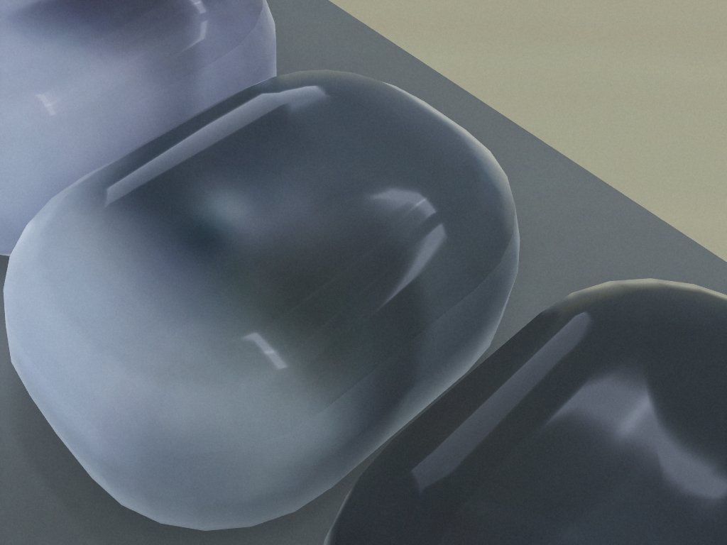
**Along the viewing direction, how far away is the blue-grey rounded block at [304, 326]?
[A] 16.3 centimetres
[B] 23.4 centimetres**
[A]

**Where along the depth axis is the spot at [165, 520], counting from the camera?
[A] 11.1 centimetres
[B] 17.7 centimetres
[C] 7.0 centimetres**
[B]

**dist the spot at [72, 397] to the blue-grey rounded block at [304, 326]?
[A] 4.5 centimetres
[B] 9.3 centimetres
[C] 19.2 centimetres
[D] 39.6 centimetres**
[A]

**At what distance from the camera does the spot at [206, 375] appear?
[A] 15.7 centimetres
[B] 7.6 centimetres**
[A]

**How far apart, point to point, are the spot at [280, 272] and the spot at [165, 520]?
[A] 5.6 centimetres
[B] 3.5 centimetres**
[A]

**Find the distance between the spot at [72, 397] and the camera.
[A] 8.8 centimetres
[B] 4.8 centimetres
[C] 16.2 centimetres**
[C]

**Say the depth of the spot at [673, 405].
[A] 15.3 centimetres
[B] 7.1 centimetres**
[A]

